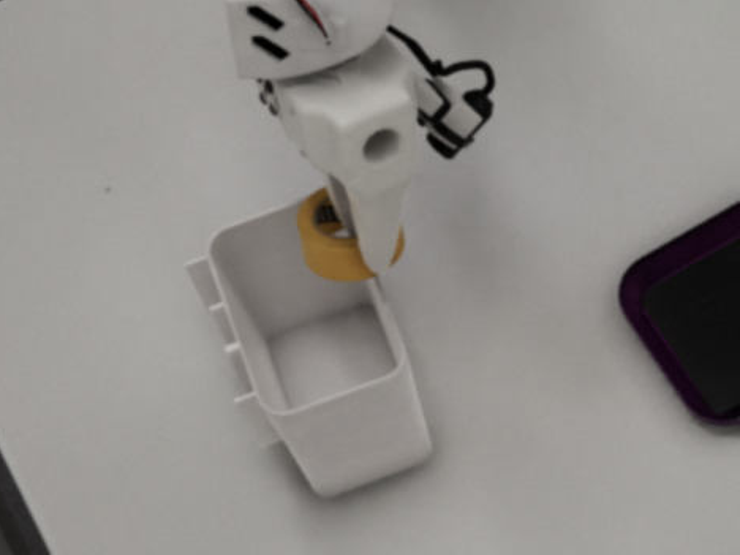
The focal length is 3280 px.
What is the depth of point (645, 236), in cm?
144.2
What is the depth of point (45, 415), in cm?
146.5
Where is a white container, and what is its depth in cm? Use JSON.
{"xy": [286, 336], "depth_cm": 145.4}
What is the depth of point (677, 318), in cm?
141.8
